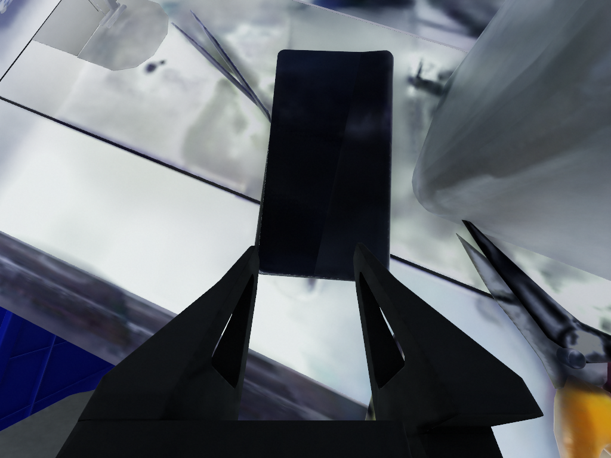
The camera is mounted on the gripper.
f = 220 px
the black smartphone left-right offset from the gripper axis - 11 mm right
end effector tip to the spot at (15, 60) distance - 304 mm
remaining TCP advance to the tweezers - 112 mm
gripper tip distance to the spot at (343, 151) - 77 mm
axial distance tip to the black smartphone - 61 mm
required lateral move for the tweezers - left
the spot at (83, 64) side-to-side offset from the gripper axis - 189 mm left
